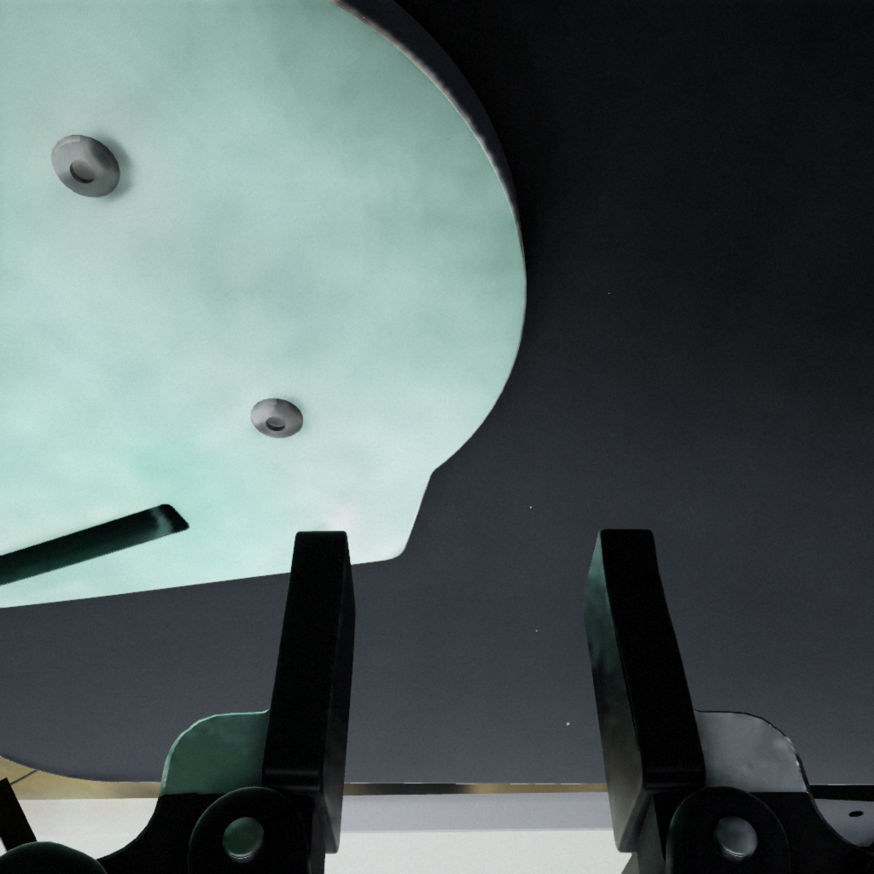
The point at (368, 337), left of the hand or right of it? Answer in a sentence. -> The point at (368, 337) is positioned to the gripper's left.
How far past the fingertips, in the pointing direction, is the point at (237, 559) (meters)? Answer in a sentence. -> The approach depth from the fingertips to the point at (237, 559) is about 0.074 m.
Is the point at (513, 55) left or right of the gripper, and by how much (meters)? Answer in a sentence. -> The left/right gap between the gripper fingers and the point at (513, 55) measures 0.010 m right.
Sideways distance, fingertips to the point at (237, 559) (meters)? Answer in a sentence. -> The horizontal offset in the image from the tool tip to the point at (237, 559) is 0.062 m left.
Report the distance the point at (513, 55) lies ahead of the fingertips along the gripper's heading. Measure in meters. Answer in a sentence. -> The gripper's remaining advance to be level with the point at (513, 55) is 0.095 m.
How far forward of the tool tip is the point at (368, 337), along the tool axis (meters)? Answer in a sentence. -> The point at (368, 337) lies ahead of the gripper tips, along the gripper axis, by 0.074 m.
